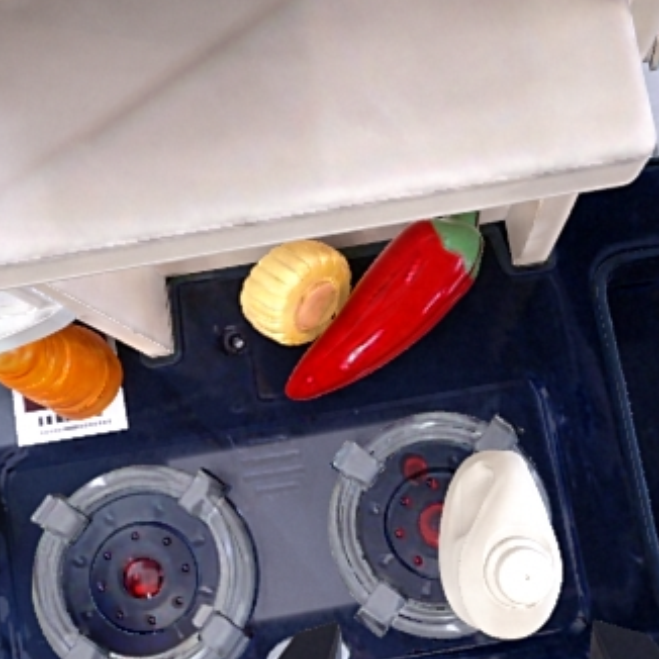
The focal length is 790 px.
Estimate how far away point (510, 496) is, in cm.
20.4
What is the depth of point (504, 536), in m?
0.20
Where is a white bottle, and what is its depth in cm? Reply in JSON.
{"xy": [510, 534], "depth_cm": 19.9}
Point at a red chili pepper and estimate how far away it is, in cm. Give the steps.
Pixel: (453, 241)
Opposite edges: (295, 400), (481, 214)
Size in the image = √((481 − 295)² + (400 − 214)²) = 263 px
Real size ≈ 9.4 cm
Distance = focal length × real size ÷ size in the image = 790 × 9.4 ÷ 263 = 28.2 cm
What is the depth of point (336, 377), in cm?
27.8
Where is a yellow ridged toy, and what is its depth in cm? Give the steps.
Pixel: (292, 314)
Opposite edges: (266, 335), (326, 244)
Size in the image = √((326 − 266)² + (335 − 244)²) = 109 px
Real size ≈ 3.8 cm
Distance = focal length × real size ÷ size in the image = 790 × 3.8 ÷ 109 = 27.5 cm
